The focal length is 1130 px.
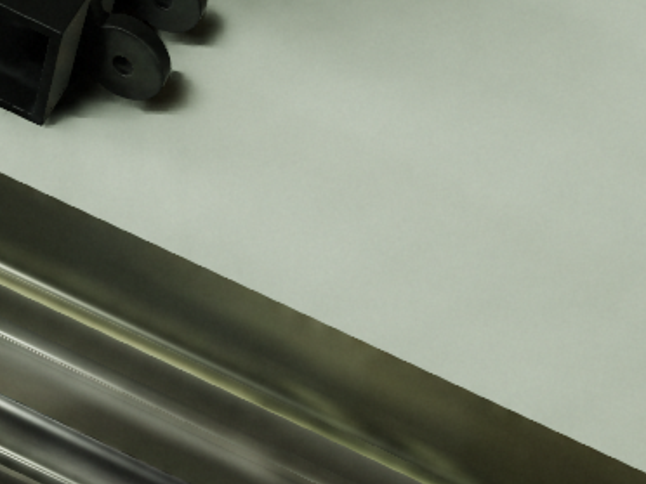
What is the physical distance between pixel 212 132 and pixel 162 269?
14.0 centimetres

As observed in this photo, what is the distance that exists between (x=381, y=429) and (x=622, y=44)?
0.855 feet

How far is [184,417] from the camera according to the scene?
187 millimetres

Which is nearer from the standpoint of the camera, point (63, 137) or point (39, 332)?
point (39, 332)

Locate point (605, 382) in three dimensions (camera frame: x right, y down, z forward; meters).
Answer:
(0.074, 0.038, 0.319)

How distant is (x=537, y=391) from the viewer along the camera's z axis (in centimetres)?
30.9

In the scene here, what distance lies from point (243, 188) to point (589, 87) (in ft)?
0.443

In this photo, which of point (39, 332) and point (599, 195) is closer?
point (39, 332)

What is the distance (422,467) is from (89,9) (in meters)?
0.165

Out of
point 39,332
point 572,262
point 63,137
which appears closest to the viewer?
point 39,332

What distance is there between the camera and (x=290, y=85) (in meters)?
0.344

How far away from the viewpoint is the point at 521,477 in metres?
0.189

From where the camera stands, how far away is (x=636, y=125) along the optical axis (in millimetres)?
386

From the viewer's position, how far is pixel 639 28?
1.370 feet

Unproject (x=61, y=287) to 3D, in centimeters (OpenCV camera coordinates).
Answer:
(-4.2, 0.7, 17.8)

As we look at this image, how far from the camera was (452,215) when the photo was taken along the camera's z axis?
1.101 feet

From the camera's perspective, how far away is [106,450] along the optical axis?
0.227m
